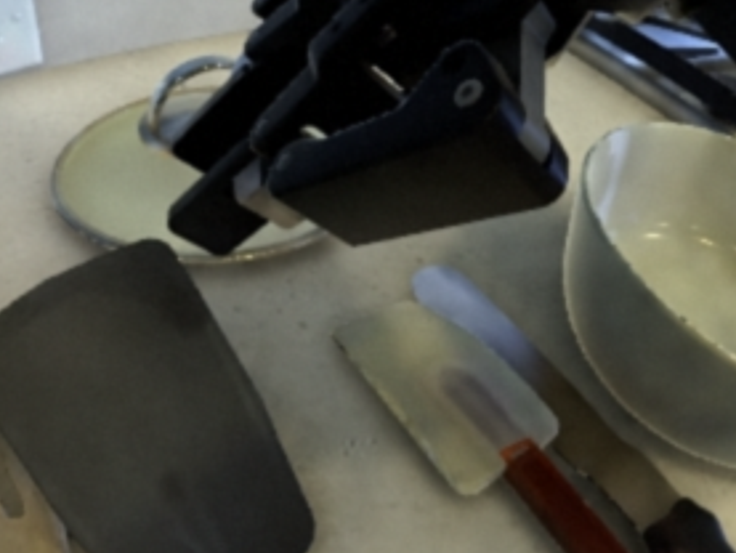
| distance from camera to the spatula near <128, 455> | 184 millimetres |
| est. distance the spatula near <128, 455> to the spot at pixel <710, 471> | 225 millimetres |
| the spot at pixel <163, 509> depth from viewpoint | 185 millimetres |
